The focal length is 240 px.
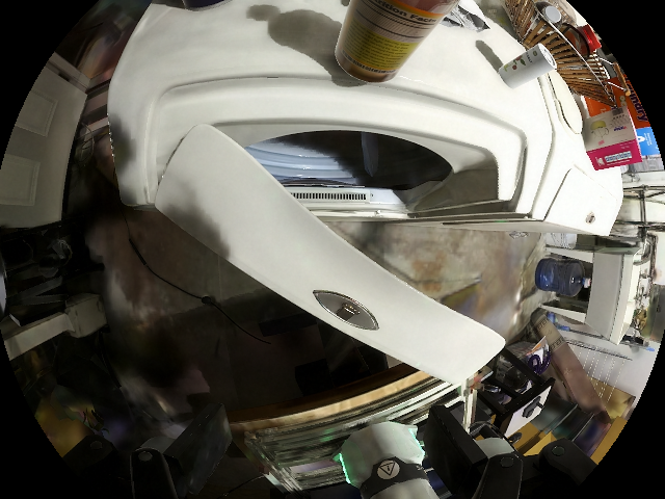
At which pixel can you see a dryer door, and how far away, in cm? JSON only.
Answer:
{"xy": [334, 290], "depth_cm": 25.6}

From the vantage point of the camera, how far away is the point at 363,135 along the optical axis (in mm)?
720

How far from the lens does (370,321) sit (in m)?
0.272

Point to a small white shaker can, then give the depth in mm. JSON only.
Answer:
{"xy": [523, 66], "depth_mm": 174}

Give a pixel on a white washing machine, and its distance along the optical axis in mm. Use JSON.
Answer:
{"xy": [576, 205], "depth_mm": 334}

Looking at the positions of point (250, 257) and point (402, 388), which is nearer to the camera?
point (250, 257)

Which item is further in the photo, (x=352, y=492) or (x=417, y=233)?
(x=417, y=233)

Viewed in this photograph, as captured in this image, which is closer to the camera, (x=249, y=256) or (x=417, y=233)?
(x=249, y=256)

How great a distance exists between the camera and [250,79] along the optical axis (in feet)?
0.632

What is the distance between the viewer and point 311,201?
2.101 ft

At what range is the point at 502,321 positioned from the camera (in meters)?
1.381

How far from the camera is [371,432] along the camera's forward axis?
340 millimetres

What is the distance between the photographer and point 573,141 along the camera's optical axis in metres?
0.258

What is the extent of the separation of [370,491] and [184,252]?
1172 millimetres

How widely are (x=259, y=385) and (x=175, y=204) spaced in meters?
1.230

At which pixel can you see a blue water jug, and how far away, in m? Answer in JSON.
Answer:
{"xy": [564, 276], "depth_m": 1.111}

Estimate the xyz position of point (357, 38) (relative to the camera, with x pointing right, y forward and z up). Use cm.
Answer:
(2.0, 13.3, 16.7)

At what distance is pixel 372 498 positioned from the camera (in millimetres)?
214

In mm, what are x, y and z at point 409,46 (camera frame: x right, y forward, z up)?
(60, 128, 158)

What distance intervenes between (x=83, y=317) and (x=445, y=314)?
162.0cm

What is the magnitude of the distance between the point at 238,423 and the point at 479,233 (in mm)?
1504
